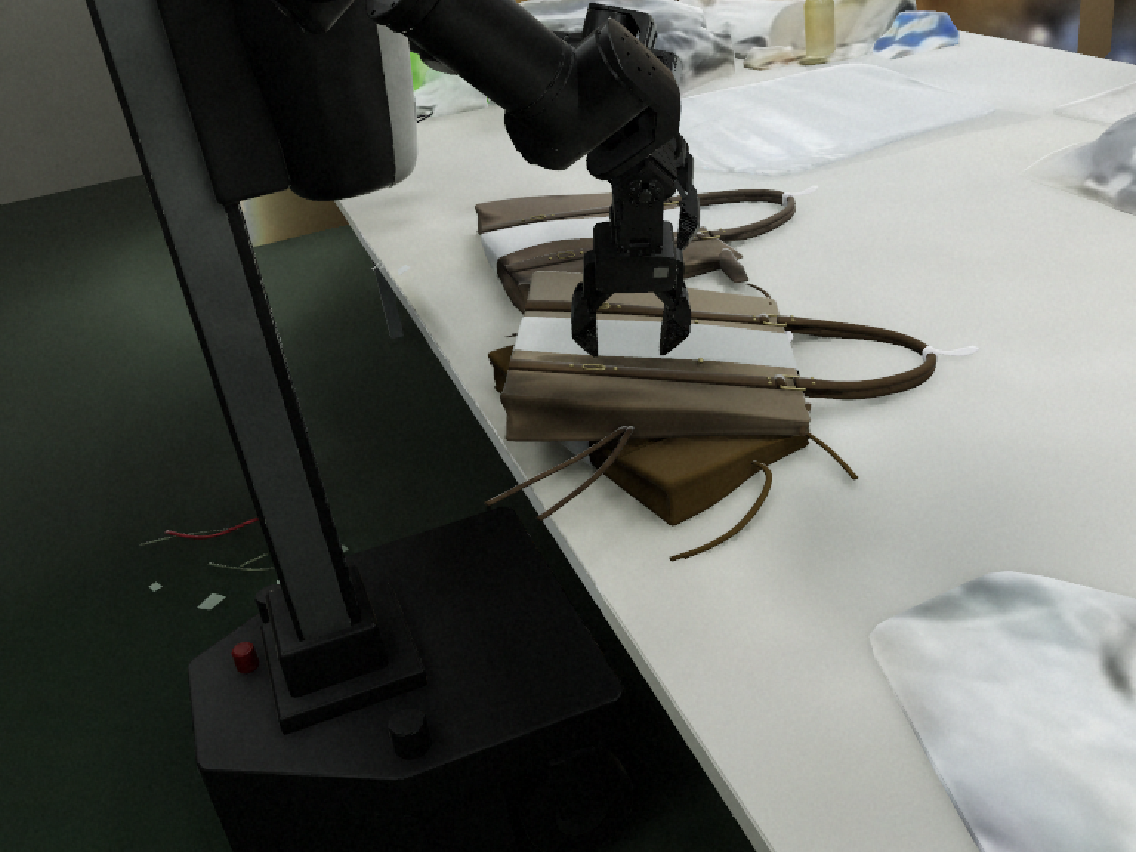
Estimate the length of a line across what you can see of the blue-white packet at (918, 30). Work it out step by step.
Actual size ≈ 18.0 cm
Opposite edges: (877, 40), (952, 23)
Size in pixels = √((952 − 877)² + (40 − 23)²) = 77 px
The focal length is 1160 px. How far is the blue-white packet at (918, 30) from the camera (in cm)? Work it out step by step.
Distance from the camera = focal length × actual size ÷ size in pixels = 1160 × 18.0 ÷ 77 = 271.2 cm
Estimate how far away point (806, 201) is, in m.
2.00
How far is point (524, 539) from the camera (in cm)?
201.0
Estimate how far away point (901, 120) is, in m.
2.30
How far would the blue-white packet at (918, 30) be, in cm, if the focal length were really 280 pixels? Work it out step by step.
Distance from the camera = focal length × actual size ÷ size in pixels = 280 × 18.0 ÷ 77 = 65.5 cm
